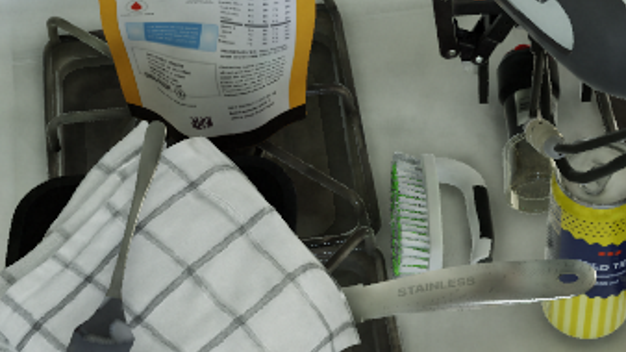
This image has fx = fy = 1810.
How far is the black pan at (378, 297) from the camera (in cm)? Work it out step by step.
Real size ≈ 2.7 cm
Opposite edges: (469, 264), (474, 309)
Size in pixels = √((474 - 469)² + (309 - 264)²) = 45 px
Distance = focal length × real size / size in pixels = 1810 × 2.7 / 45 = 108.6 cm
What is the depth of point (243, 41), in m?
1.16
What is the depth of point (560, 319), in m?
1.15
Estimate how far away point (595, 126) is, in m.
1.27
